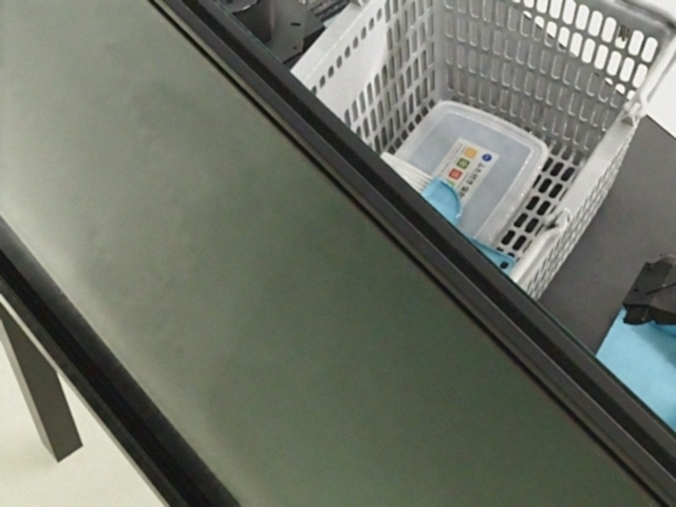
[request] How far does pixel (342, 258) lie from the point of view of this shot?
[reply] Roughly 0.83m
[request] I wonder if pixel (165, 60) is further away from the camera than the grey basket at (341, 97). (yes/no)
[reply] No
[request] What's the depth to pixel (473, 105)?
[reply] Roughly 1.89m
[request] Estimate the distance from the camera to pixel (212, 244).
[reply] Roughly 1.02m
[request] how far is it the grey basket at (341, 97) to pixel (473, 105)
[reply] Roughly 0.27m
[request] What's the camera's distance to pixel (131, 274)?
[reply] Roughly 1.26m
